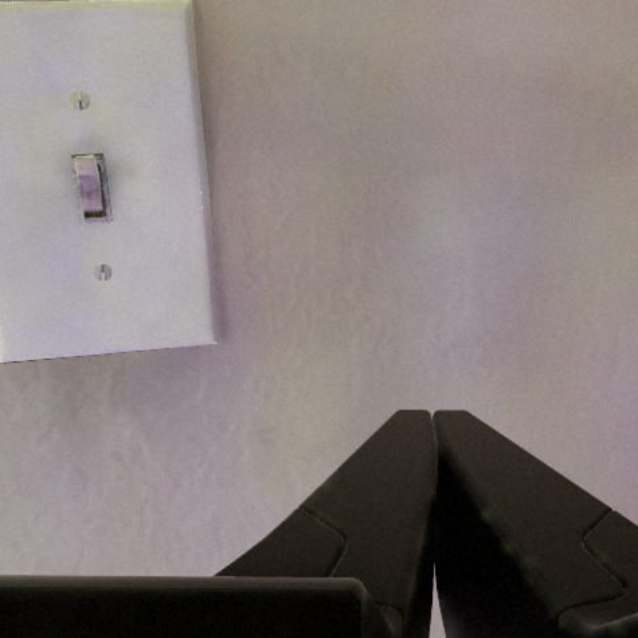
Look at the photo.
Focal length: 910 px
Would the hand remain short of the light switch toggle following a 100 millimeters forward move along its axis? Return a boolean.

True

What vertical correction in the tool frame aligns the tool tip with the light switch at pixel (67, 59)?

Up 32 millimeters.

Which side of the fingers is the light switch toggle on, and how far over?

Left 105 millimeters.

Q: lateral offset of the light switch at pixel (67, 59) from the end effector's fingertips.

Left 108 millimeters.

